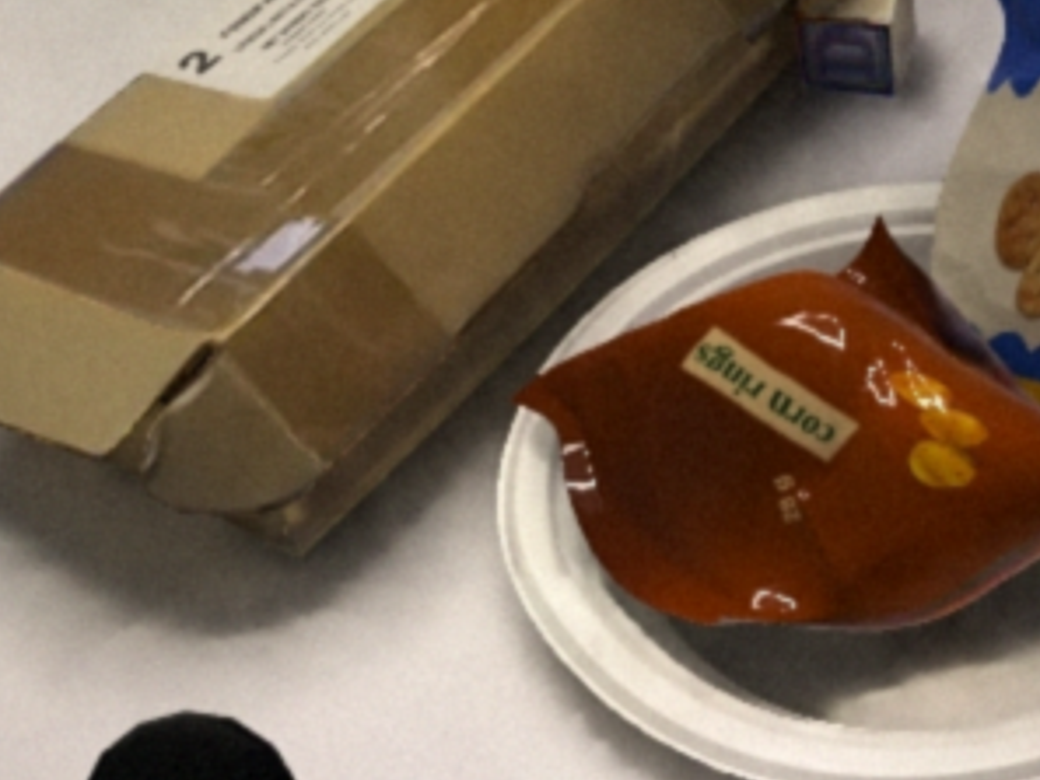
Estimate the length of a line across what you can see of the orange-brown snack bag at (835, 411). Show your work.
Physical size: about 9.9 cm
Edge pixels: (774, 276), (928, 618)
Size in pixels = sqrt((928 - 774)^2 + (618 - 276)^2) = 375 px
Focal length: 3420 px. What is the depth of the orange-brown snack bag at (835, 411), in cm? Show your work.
Depth = focal length * physical size / size in pixels = 3420 * 9.9 / 375 = 90.3 cm
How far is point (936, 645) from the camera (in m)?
0.903
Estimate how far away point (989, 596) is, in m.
0.913
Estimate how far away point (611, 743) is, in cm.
88.9
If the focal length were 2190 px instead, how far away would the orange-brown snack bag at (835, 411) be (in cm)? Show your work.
Depth = focal length * physical size / size in pixels = 2190 * 9.9 / 375 = 57.8 cm
